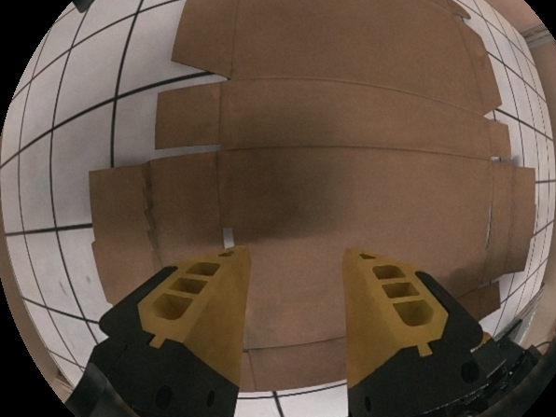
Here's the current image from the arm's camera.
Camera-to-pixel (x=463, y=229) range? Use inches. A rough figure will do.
~7 inches.
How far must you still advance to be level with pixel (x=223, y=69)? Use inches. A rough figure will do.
~3 inches.
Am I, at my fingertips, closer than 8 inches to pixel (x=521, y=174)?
No.
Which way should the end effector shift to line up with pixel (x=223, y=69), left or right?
Left.
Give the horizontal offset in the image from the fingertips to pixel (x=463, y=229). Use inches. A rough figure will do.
Right: 7 inches.
